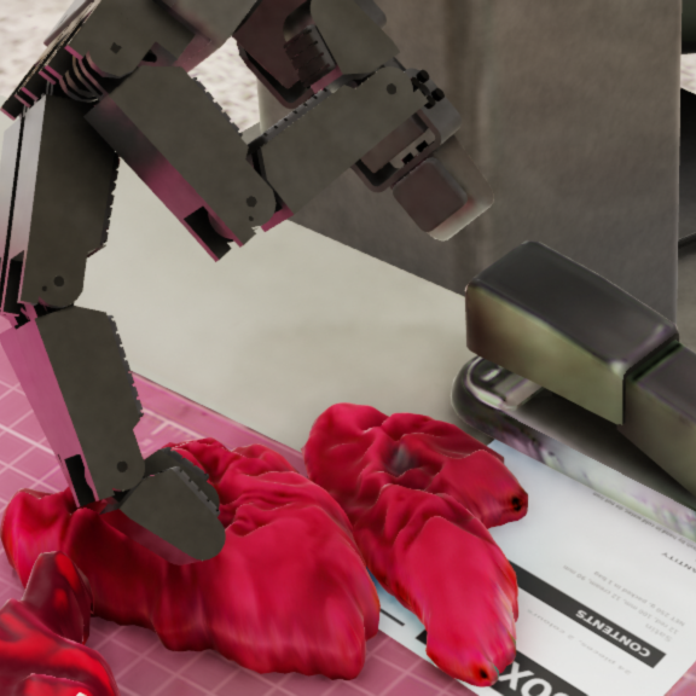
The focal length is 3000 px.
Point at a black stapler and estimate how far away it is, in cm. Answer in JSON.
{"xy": [587, 390], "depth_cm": 86.7}
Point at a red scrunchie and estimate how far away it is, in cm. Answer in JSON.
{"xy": [425, 503], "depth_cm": 84.8}
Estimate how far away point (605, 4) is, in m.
1.241
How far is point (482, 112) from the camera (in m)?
1.214
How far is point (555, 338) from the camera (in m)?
0.865
